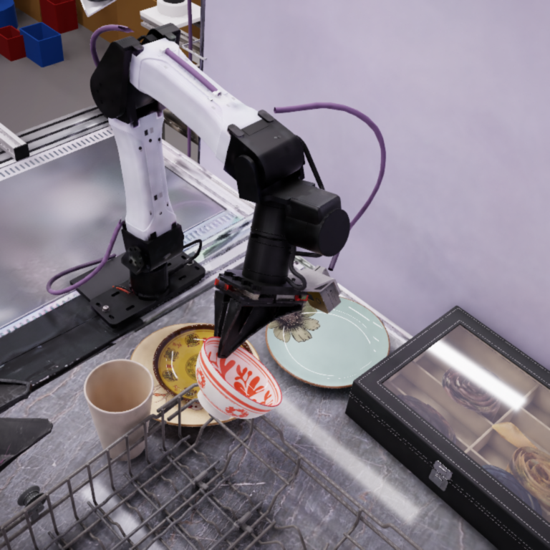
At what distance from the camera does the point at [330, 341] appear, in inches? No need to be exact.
Roughly 46 inches.
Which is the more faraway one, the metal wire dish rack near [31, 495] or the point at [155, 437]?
The point at [155, 437].
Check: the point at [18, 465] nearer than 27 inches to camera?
No.
